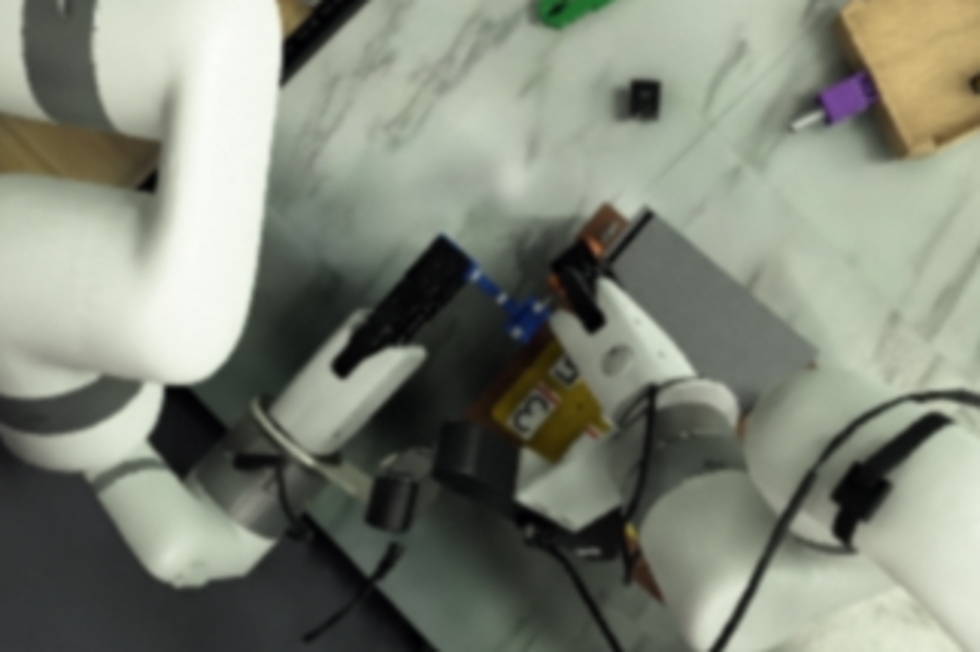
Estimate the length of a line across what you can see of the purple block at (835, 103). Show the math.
Physical size ≈ 6.9 cm
Opposite edges: (789, 127), (870, 86)
Size in pixels = √((870 - 789)² + (127 - 86)²) = 91 px
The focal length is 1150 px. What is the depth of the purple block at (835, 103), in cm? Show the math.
Distance = focal length × physical size / size in pixels = 1150 × 6.9 / 91 = 87.2 cm
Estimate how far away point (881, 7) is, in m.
0.940
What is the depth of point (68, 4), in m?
0.488
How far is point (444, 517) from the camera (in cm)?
95.2
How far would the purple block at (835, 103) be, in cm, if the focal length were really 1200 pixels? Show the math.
Distance = focal length × physical size / size in pixels = 1200 × 6.9 / 91 = 91.0 cm
